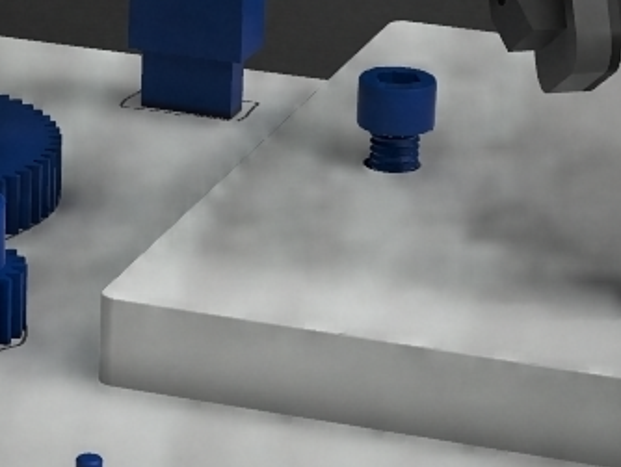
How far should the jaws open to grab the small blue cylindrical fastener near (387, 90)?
Roughly 0.5 in.
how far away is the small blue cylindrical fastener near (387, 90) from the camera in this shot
Roughly 24.8 in.
